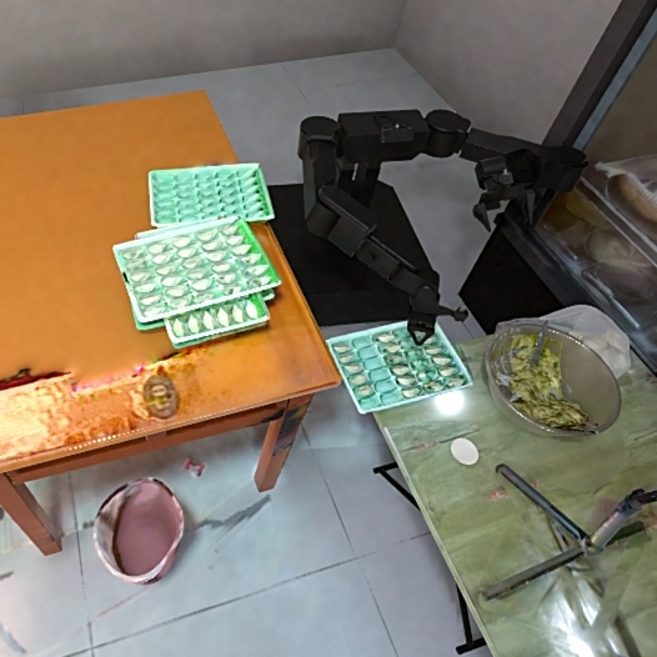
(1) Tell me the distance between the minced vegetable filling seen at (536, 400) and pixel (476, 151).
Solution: 0.74 m
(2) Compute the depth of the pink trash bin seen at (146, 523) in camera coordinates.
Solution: 1.75 m
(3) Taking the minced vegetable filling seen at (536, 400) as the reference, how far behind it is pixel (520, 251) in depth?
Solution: 0.43 m
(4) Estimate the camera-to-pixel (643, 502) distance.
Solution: 1.20 m
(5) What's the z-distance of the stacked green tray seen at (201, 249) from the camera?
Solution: 1.32 m
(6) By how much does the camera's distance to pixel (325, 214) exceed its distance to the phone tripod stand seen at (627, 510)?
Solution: 0.21 m
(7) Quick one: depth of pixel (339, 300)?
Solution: 2.13 m
